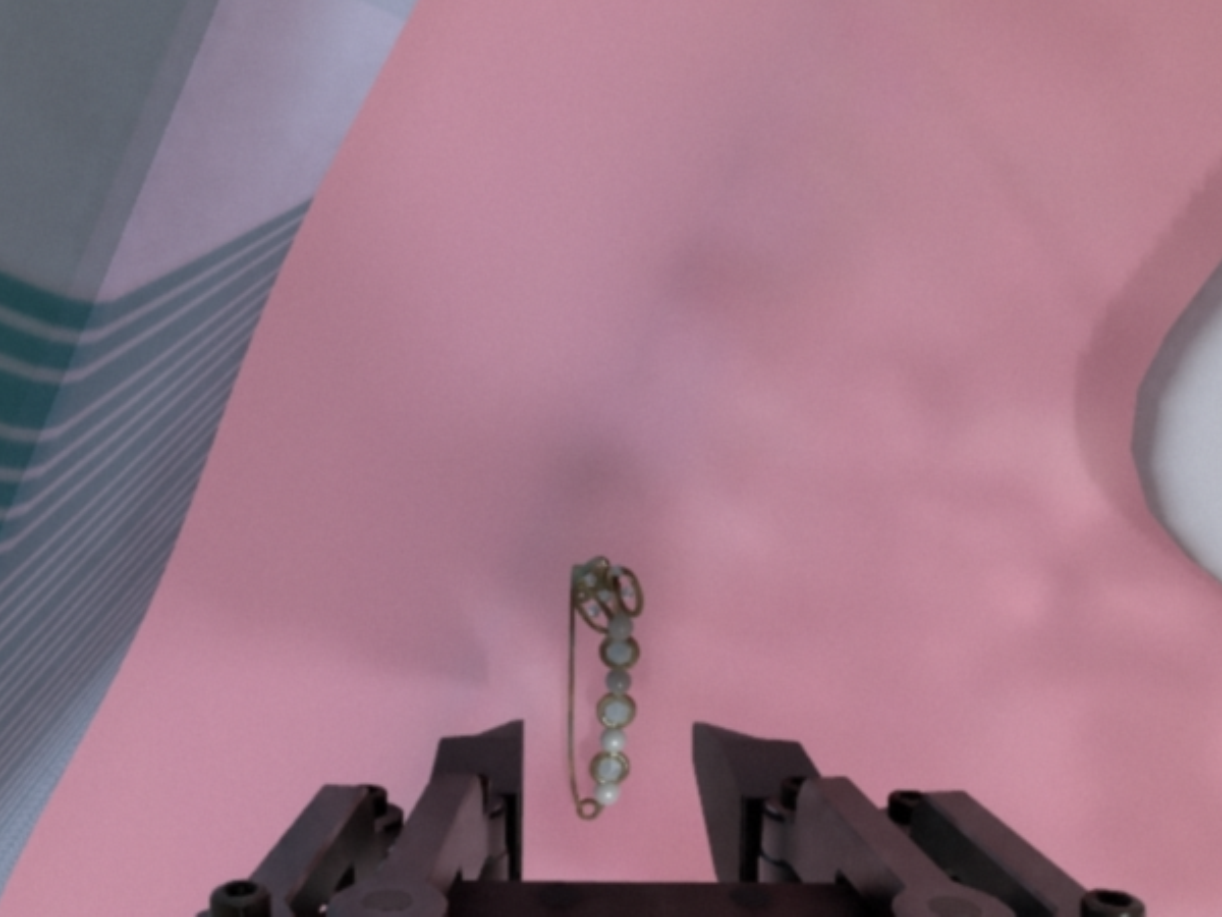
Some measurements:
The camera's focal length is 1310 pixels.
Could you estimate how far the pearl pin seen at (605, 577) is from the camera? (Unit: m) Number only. 0.241
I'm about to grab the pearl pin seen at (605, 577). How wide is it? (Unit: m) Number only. 0.012
